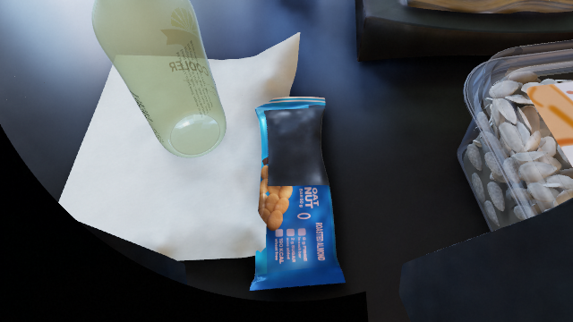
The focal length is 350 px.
How far does the camera sit from the snack wrapper at (288, 227)?
A) 5.6 in B) 7.8 in C) 11.0 in
-> B
Give me the range from the camera to the bottle at (137, 29).
A) 3.7 in B) 5.9 in
-> B
Depth comparison between the spot at pixel (228, 256) and the spot at pixel (431, 62): which is farther?
A) the spot at pixel (228, 256) B) the spot at pixel (431, 62)
-> B
Which is the more distant of the spot at pixel (35, 277) and the spot at pixel (335, 38)?
A) the spot at pixel (335, 38) B) the spot at pixel (35, 277)
-> A
Looking at this photo, what's the depth of the spot at pixel (229, 54)?
A) 11.5 in B) 5.4 in
-> A
Work out how far the snack wrapper at (288, 227) is from the bottle at (137, 29).
A) 4.9 in B) 1.4 in C) 2.6 in
-> A
Give the depth of the spot at pixel (380, 85) relative to the camera.
A) 10.6 in B) 5.6 in C) 19.9 in
-> A
What distance is there between the spot at pixel (431, 62) and the spot at pixel (228, 256)?
A) 8.5 in B) 14.7 in C) 4.9 in D) 25.4 in
-> A
